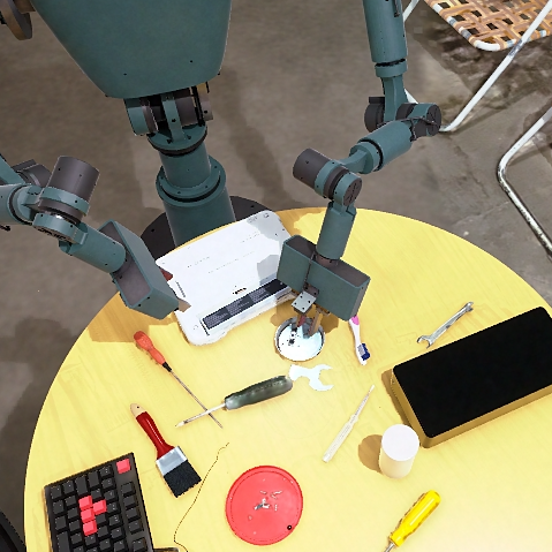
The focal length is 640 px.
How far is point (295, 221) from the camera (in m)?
1.30
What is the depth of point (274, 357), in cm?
114.0
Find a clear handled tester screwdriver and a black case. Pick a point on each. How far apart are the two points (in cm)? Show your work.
Clear handled tester screwdriver: pixel (334, 446), depth ≈ 104.2 cm
Black case: pixel (494, 372), depth ≈ 106.1 cm
Gap in the image plane ≈ 28.9 cm
Depth gap = 106.1 - 104.2 = 1.9 cm
Distance = sqrt(gap in the image plane^2 + depth gap^2) = sqrt(28.9^2 + 1.9^2) = 29.0 cm
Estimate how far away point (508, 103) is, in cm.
258.4
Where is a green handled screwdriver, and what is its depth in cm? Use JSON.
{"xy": [259, 392], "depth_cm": 107.2}
